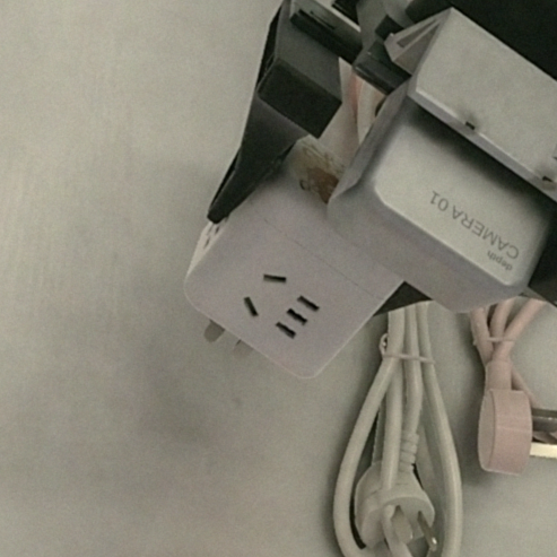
- What distance separates pixel (257,243) from the camera? Measure in cm. Roughly is fine. Leave out the unit.
= 35
- In the actual world, pixel (257,243) is how far from pixel (104,52)? Measure in cm. Roughly is fine. Leave out the unit.
= 16
- Find the depth of pixel (391,72). Measure in cm. Roughly is fine. Leave out the unit.
= 27
- Checking: how far is pixel (319,263) from my camera right now? Measure in cm. Roughly is fine. Leave out the unit.
= 35
- Between pixel (301,246) and pixel (488,192), how far is it? Measure in cm. Roughly is fine. Leave out the unit.
= 13
- depth from camera for pixel (318,37)
Measure in cm. Roughly is fine. Leave out the unit.
= 31
- Which one's nearer, pixel (301,246) or pixel (104,52)?
= pixel (301,246)
